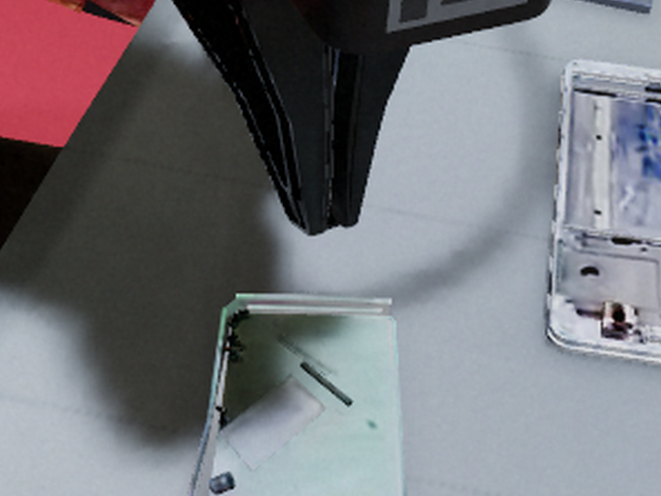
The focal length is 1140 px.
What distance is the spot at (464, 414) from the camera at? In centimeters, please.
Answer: about 30.8 centimeters
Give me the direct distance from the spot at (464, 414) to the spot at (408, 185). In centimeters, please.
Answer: about 9.1 centimeters
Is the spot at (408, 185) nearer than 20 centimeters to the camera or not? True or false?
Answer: false
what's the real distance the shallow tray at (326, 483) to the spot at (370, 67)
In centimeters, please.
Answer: about 10.7 centimeters
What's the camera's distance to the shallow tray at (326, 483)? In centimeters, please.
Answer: about 28.9 centimeters
